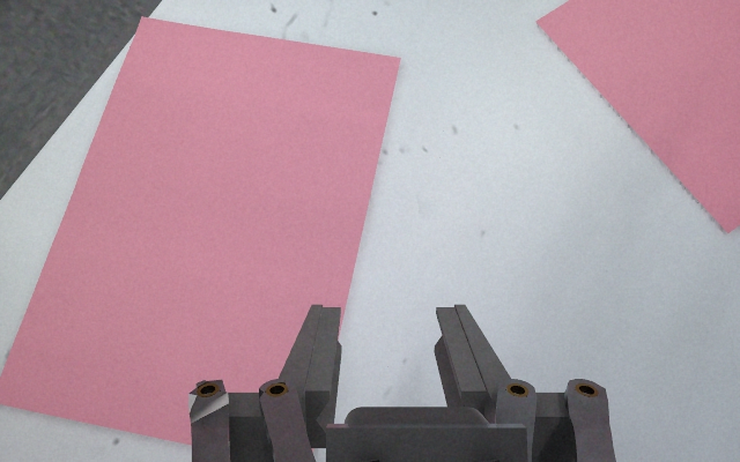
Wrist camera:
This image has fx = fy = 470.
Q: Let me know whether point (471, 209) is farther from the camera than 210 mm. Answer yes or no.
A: yes
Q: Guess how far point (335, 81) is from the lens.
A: about 357 mm
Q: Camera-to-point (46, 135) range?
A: about 1218 mm
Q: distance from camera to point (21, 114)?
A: about 1234 mm
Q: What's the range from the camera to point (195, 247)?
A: about 324 mm
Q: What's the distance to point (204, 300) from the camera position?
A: about 314 mm
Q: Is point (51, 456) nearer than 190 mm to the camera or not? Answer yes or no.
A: no
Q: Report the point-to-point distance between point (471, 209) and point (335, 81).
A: about 142 mm
